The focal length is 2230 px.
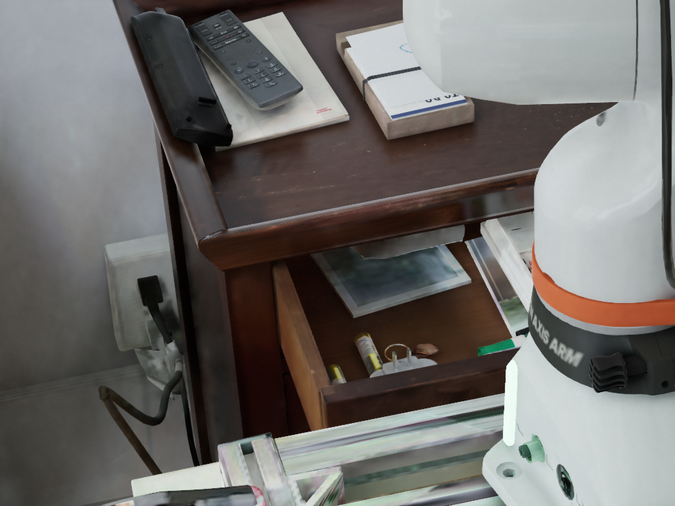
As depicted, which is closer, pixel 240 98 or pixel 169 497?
pixel 169 497

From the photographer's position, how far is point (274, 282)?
1.870 metres

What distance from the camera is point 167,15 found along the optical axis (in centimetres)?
205.9

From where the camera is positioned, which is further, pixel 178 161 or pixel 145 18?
pixel 145 18

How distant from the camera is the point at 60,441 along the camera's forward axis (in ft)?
8.090

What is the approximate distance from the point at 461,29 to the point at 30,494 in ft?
4.592

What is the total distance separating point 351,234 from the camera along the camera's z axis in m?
1.837

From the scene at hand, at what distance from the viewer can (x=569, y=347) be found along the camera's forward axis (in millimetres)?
1347

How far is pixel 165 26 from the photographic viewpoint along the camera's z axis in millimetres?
2038

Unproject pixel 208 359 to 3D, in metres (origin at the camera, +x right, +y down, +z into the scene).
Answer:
(-0.128, 0.106, 2.219)

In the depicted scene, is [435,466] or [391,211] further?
[391,211]

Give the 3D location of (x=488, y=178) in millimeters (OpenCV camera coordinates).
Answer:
(126, -62, 1851)

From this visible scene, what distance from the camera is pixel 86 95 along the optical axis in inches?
87.82

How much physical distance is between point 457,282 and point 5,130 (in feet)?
1.787

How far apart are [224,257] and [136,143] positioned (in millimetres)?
489

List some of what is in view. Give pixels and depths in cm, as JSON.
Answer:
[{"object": "dark grey remote", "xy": [258, 81], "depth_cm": 197.5}, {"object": "battery", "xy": [372, 365], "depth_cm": 184.7}, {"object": "grey-brown rectangular block", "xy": [426, 126], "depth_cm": 194.4}, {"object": "long black bar", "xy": [188, 104], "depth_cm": 192.9}]

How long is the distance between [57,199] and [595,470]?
1071 mm

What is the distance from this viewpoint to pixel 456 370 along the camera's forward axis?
5.717 feet
